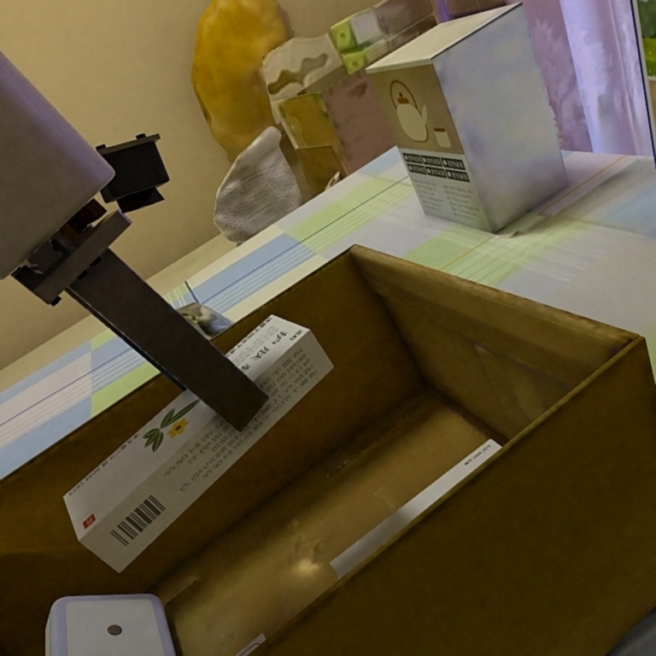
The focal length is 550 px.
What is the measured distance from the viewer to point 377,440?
39.0 cm

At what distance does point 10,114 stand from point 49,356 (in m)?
1.870

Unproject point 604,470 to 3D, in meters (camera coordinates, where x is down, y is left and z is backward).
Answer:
(0.049, -0.096, -0.190)

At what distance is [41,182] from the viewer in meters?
0.138

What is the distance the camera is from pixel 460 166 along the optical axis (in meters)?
0.538

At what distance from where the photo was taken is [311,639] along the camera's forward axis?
15.5 centimetres

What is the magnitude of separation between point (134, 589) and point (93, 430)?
0.122 metres

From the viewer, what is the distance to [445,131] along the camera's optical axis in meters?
0.524

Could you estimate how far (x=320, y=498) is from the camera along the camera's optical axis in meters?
0.368

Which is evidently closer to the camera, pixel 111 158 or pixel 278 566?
pixel 111 158

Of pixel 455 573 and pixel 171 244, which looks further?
pixel 171 244

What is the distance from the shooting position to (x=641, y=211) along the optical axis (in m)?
0.477

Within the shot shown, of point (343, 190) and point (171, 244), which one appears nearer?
point (343, 190)

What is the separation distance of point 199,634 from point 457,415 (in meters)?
0.210

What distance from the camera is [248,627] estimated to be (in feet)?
1.019

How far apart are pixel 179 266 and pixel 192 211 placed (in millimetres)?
224

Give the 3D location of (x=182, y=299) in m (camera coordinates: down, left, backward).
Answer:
(-0.044, 0.222, -0.833)

